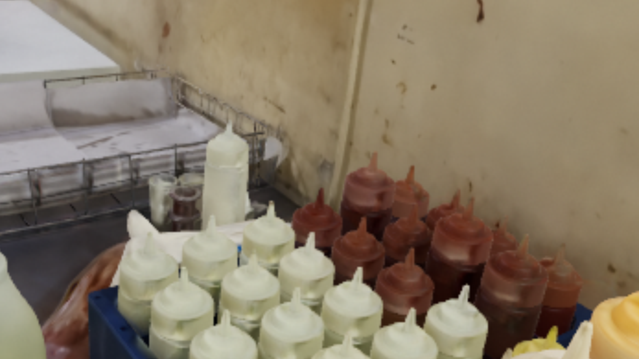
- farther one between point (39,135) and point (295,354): point (39,135)
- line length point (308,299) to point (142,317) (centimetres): 15.8
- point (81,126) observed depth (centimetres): 135.7
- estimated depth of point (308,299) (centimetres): 72.3
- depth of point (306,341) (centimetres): 62.5
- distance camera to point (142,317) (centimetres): 68.8
